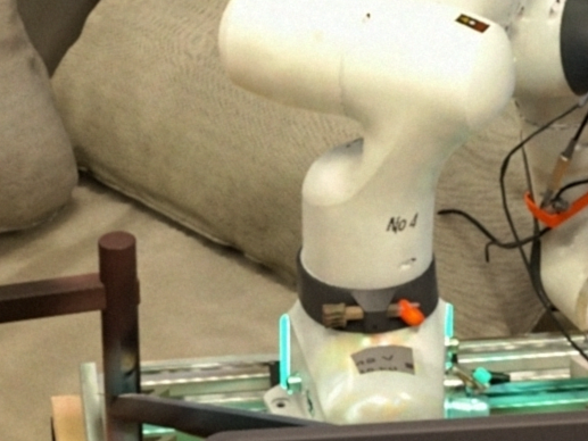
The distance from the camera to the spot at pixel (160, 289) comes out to 442cm.
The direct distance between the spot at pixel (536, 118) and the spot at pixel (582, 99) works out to 18cm.
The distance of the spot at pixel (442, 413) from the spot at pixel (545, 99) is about 44cm.
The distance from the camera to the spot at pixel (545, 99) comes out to 385cm.
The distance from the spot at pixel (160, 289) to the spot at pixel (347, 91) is 101cm.
